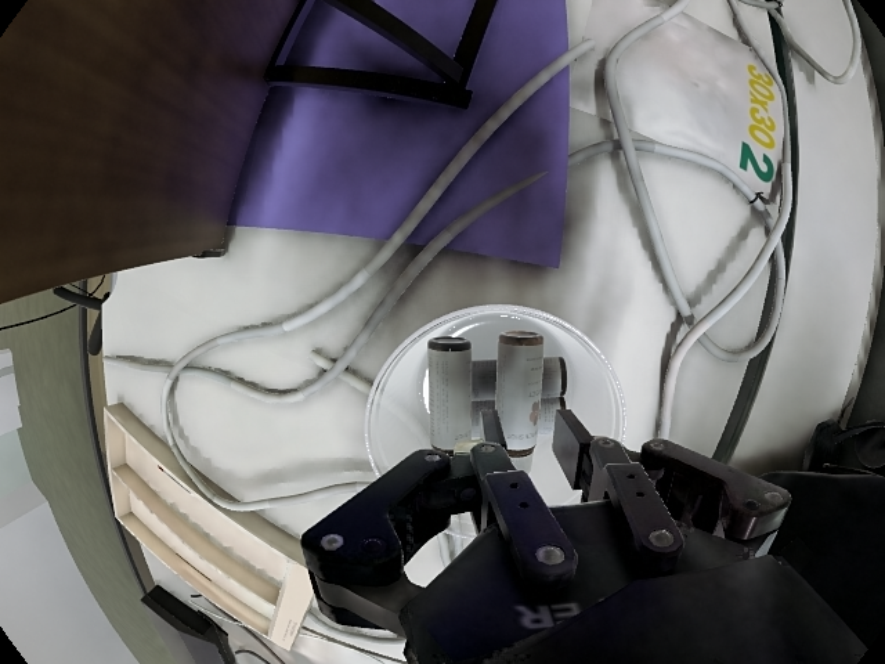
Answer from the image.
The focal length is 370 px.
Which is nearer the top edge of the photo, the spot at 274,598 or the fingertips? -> The fingertips.
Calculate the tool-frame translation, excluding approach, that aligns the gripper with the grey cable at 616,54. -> Right 2.6 in, then up 8.3 in.
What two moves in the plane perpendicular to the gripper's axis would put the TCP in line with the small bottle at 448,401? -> Left 1.4 in, then up 0.3 in.
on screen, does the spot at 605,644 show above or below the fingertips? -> Below.
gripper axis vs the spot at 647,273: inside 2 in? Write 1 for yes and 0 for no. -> 0
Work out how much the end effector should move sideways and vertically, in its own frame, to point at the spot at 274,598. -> Left 8.3 in, then down 9.4 in.
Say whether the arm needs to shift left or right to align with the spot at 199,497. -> Left.
